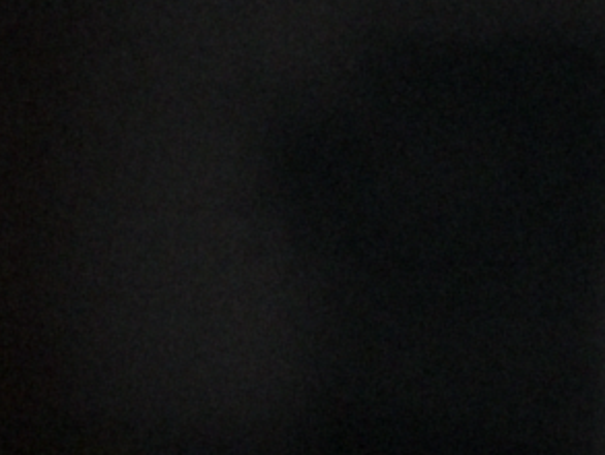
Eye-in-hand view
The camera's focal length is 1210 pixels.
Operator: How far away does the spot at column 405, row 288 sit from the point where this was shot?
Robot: around 3in
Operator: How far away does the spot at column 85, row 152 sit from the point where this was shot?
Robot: around 4in
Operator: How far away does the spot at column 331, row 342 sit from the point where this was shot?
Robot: around 4in
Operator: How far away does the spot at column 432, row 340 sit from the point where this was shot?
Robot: around 3in
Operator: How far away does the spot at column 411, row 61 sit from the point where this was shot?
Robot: around 3in
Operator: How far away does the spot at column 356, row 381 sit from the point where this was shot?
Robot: around 4in
